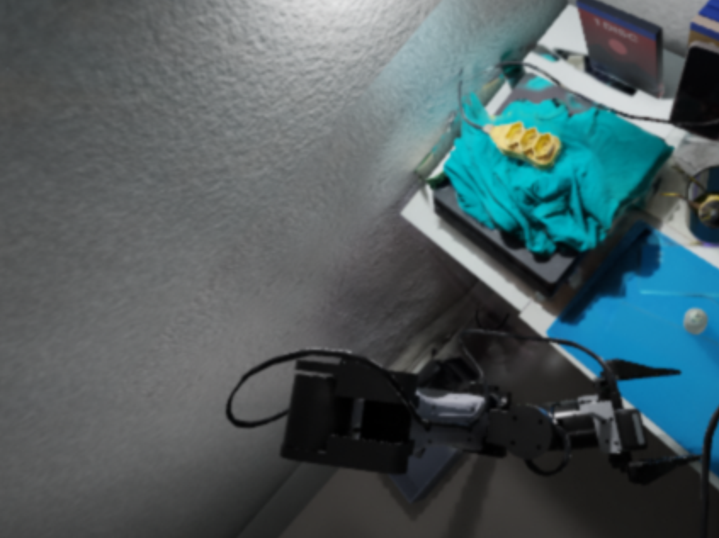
- At what distance from the camera does point (398, 11) appear (cm)? Leave out the unit.
= 70.0
- Please determine how far apart the yellow gadget near (537, 145) and point (339, 50) are. Answer in cm. Leave out the unit.
= 30.7
- In this image, which is closer: the yellow gadget near (537, 145) or point (157, 467)?
= yellow gadget near (537, 145)
- How much greater is the camera distance to the teal cloth near (556, 206) than to point (220, 77) (cm)? Leave out the unit.
= 10.8
- What depth would a depth sensor at the camera report for the dark grey slab near (534, 274) (cm)? Leave out the unit.
= 76.1
